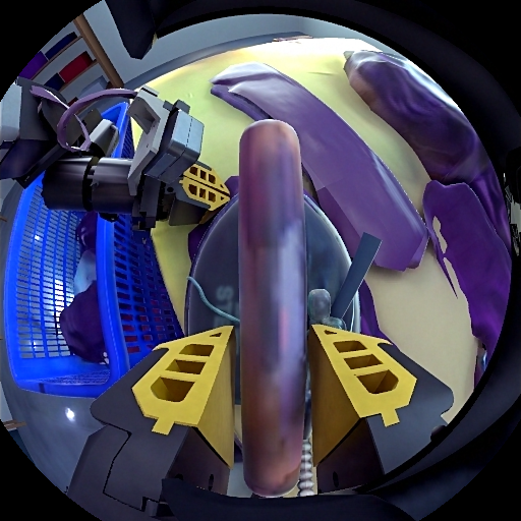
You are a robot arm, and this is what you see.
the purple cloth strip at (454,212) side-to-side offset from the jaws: 10.0 inches to the right.
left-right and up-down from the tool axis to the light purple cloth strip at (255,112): 0.7 inches to the left, then 6.3 inches up.
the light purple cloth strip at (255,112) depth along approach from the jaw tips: 10.2 inches.
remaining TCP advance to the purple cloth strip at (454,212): 5.4 inches.
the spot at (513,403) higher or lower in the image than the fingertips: Lower.
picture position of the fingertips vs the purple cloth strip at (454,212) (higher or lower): Lower.
